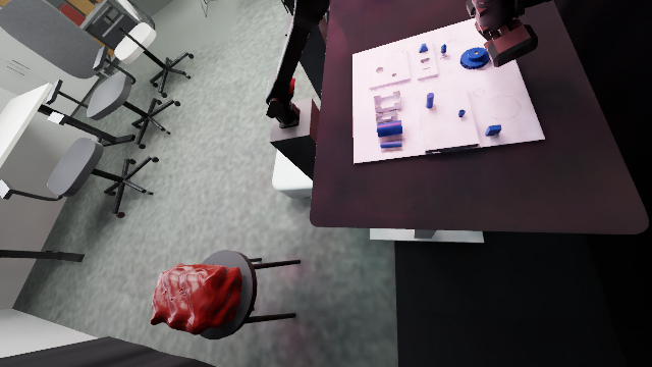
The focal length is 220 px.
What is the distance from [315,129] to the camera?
2.302ft

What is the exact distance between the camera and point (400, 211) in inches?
18.96

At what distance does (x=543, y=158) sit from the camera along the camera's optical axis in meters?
0.423

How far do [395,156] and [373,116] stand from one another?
0.136 m

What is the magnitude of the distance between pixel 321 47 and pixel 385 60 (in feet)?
1.366

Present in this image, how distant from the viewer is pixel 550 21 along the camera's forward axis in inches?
20.18

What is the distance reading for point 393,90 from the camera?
592mm

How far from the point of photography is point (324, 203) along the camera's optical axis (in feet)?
1.815

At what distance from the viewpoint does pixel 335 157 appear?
0.589 meters

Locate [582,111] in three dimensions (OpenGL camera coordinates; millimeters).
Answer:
(503, 141, -428)

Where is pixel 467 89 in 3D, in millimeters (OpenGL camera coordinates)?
(337, 225, -520)

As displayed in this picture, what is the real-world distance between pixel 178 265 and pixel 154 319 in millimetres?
174

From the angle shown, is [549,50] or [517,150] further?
[549,50]

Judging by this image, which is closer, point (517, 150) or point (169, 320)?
point (517, 150)

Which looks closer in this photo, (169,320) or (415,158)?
(415,158)

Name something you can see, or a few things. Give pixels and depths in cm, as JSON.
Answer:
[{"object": "stool", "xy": [250, 276], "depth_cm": 89.0}, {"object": "white task board", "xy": [379, 88], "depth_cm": 61.1}, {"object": "blue disc", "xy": [470, 56], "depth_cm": 52.4}, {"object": "red bag", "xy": [201, 294], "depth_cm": 71.7}, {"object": "large blue cylinder", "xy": [381, 133], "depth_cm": 53.0}]

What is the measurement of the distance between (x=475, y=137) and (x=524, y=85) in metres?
0.167

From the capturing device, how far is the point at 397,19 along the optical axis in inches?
27.04
